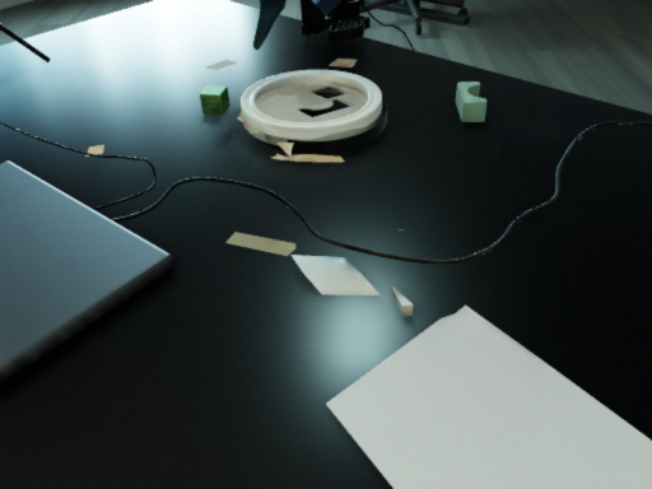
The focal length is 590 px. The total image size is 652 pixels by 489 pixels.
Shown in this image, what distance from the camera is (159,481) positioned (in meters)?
0.378

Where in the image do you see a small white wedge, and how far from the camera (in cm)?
(408, 311), 48.2 cm

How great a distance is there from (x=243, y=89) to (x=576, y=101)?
0.454 meters

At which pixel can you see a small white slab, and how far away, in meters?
[345,283], 0.509 meters

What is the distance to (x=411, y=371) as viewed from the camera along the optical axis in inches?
17.24

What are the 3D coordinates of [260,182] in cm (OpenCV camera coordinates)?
(-7.2, -6.8, 65.3)

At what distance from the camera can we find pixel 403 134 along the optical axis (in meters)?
0.729

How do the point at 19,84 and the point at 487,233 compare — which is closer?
the point at 487,233

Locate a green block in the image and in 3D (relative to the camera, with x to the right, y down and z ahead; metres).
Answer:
(214, 106), at (-0.146, -0.181, 0.777)

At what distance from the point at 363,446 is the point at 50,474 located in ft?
0.669

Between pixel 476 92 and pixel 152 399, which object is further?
pixel 476 92

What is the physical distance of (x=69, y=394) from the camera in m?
0.435

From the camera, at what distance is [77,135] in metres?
0.754

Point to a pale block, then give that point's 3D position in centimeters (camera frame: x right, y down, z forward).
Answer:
(469, 111), at (17.7, -16.5, 73.6)

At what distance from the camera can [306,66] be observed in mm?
907

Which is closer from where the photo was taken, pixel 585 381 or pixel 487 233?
pixel 585 381

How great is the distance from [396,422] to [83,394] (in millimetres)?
228

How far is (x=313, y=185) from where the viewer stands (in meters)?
0.645

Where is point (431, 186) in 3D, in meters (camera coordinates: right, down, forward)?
(0.112, -0.062, 0.636)

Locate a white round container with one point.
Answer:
(288, 102)

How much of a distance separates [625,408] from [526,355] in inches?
2.87

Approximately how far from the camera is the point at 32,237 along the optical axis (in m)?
0.559
